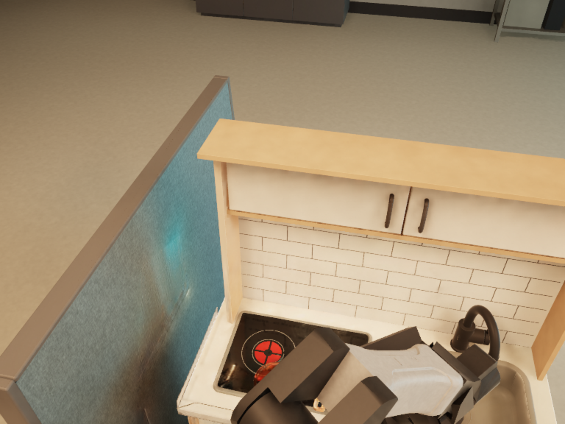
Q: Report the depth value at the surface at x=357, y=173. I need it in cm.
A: roughly 74.3 cm
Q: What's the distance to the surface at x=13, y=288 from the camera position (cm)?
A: roughly 205.6 cm
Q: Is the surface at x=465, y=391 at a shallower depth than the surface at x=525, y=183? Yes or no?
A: yes
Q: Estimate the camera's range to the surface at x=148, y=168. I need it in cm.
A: roughly 111.4 cm
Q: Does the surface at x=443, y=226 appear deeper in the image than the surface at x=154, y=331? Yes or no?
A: no
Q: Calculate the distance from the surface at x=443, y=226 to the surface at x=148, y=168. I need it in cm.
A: roughly 62.8 cm
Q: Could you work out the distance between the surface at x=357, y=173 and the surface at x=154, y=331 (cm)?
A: roughly 64.4 cm
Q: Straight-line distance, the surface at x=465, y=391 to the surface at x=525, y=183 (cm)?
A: roughly 31.0 cm
